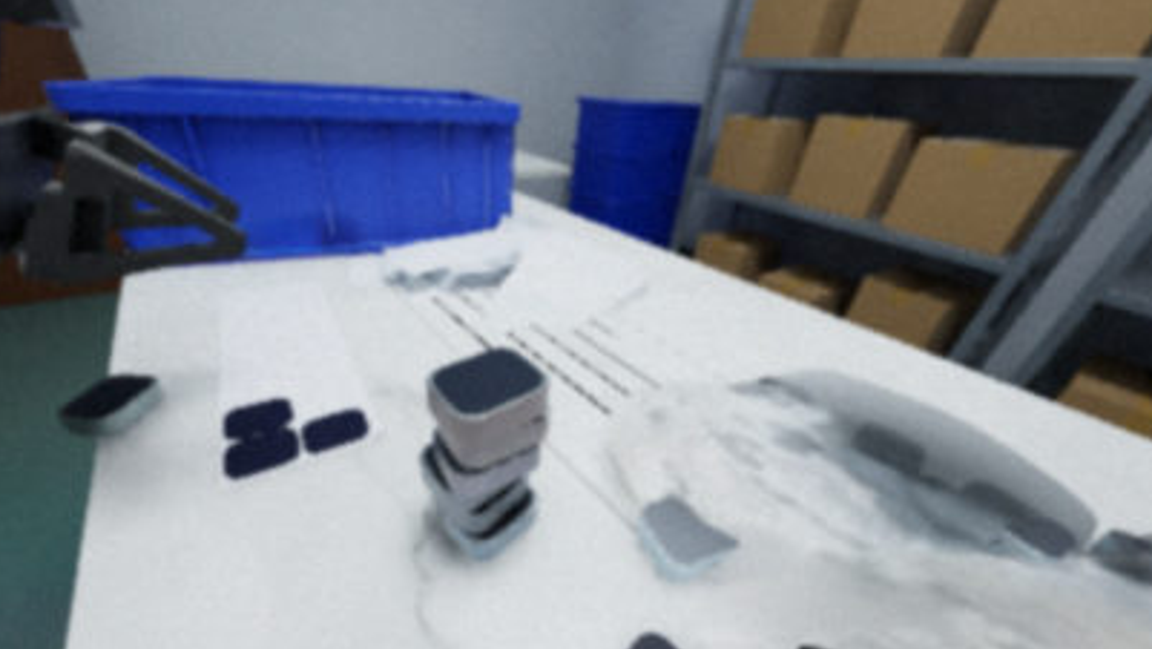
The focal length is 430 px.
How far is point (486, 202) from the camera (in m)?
0.738
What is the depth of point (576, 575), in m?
0.269
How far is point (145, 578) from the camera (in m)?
0.254
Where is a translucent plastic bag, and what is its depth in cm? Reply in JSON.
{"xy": [909, 492], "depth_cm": 29.9}
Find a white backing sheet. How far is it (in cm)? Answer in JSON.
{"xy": [277, 331], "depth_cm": 48.9}
